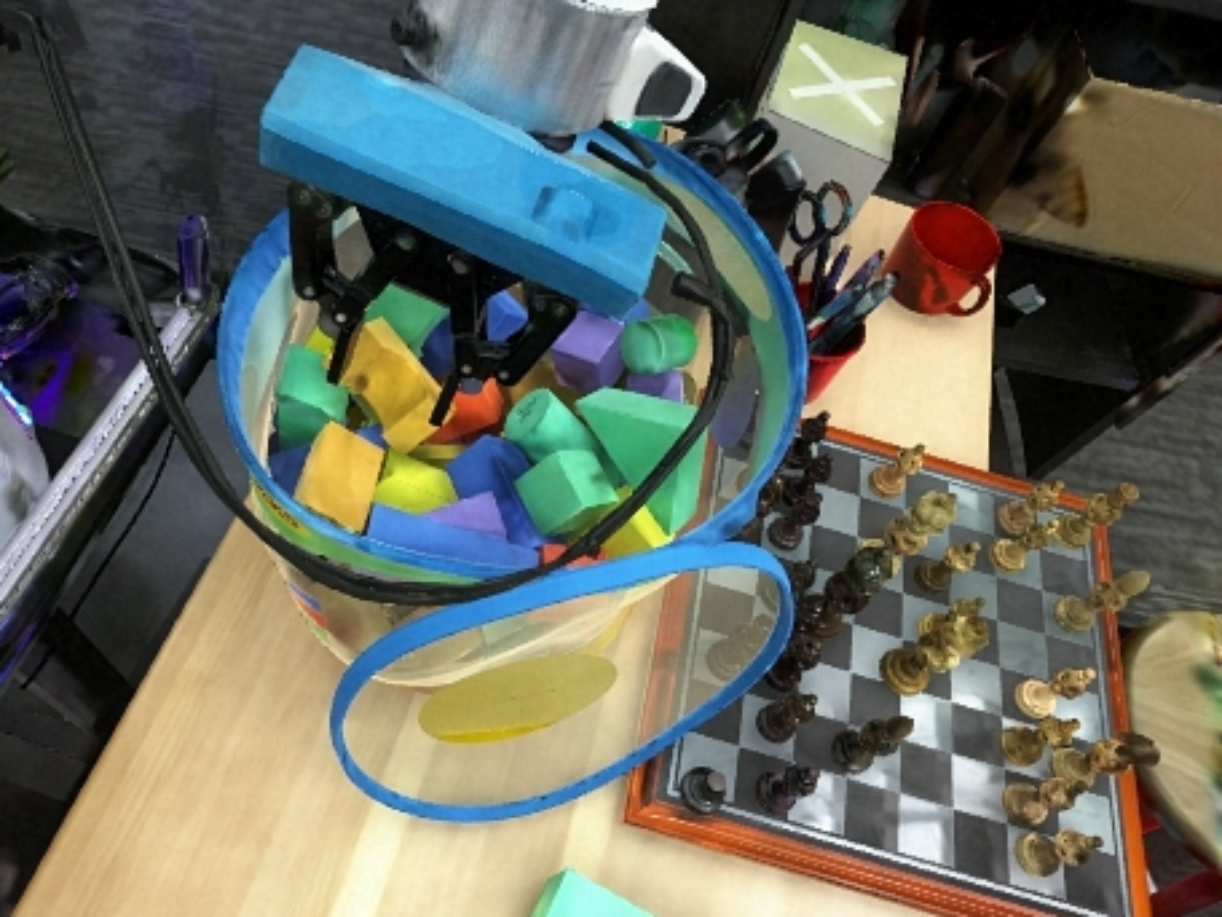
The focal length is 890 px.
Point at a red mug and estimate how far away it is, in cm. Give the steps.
Pixel: (939, 242)
Opposite edges: (925, 313), (960, 206)
Apparent size = √((960 − 925)² + (313 − 206)²) = 113 px
Real size ≈ 11.1 cm
Depth = focal length × real size ÷ apparent size = 890 × 11.1 ÷ 113 = 87.4 cm
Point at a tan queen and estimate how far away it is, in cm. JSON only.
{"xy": [907, 666], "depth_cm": 66.1}
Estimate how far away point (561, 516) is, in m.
0.50
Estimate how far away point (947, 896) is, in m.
0.60
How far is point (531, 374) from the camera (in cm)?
62.9
